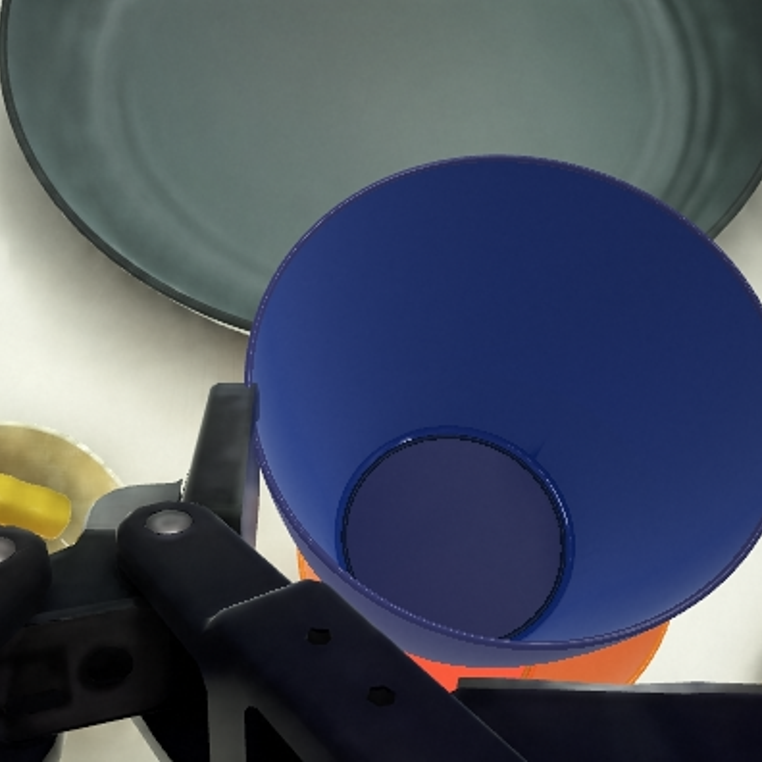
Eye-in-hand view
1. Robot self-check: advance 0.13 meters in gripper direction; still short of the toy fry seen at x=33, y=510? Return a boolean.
false
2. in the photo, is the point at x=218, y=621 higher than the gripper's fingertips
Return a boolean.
False.
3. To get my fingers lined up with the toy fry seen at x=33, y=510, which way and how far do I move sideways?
10.2 centimeters left, roughly.
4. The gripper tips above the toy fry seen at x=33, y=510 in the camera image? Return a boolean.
True.
